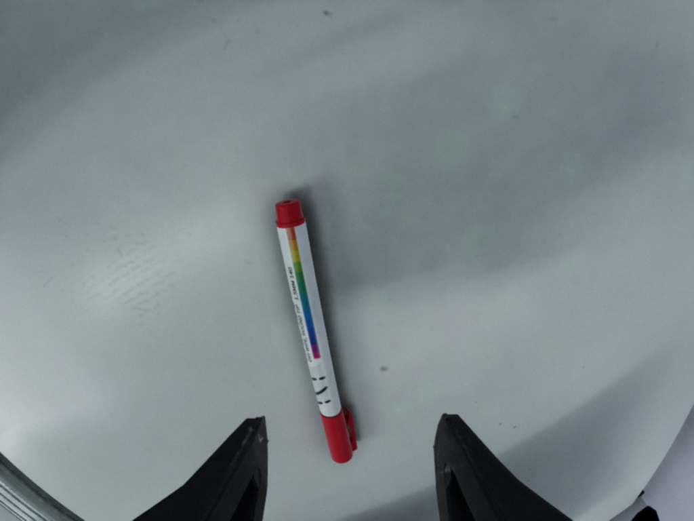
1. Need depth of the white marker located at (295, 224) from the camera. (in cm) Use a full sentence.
The white marker located at (295, 224) lies at roughly 11.6 cm from the camera.
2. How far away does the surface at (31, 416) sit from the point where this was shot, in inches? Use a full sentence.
From where the picture was taken, the surface at (31, 416) is about 5.9 in away.
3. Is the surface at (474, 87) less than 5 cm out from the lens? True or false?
False
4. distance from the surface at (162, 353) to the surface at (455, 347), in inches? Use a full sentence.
The distance of the surface at (162, 353) from the surface at (455, 347) is about 5.4 in.
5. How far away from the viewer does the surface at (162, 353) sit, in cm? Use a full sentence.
Looking through the camera, the surface at (162, 353) is about 14.2 cm away.
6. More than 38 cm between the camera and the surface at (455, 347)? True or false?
False
